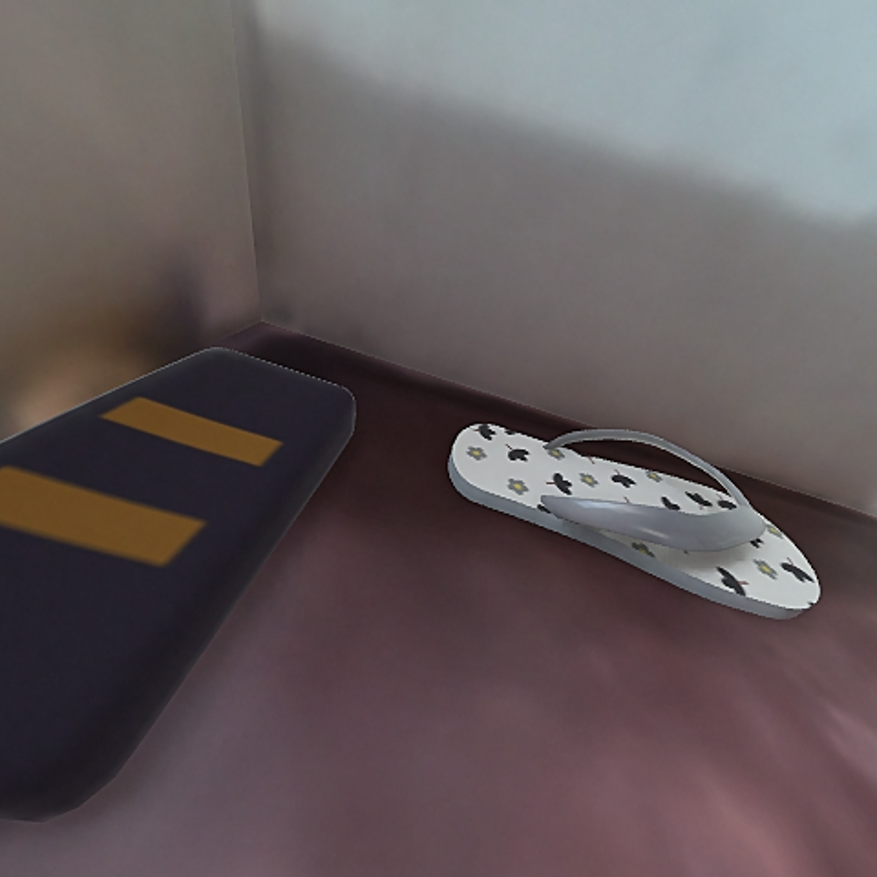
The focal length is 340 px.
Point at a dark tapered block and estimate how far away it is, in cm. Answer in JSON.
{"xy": [101, 512], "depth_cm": 10.1}
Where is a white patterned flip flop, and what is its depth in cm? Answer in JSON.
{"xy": [507, 464], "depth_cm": 22.0}
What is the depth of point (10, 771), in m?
0.065
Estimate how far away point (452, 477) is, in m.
0.210
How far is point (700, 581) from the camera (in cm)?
18.7
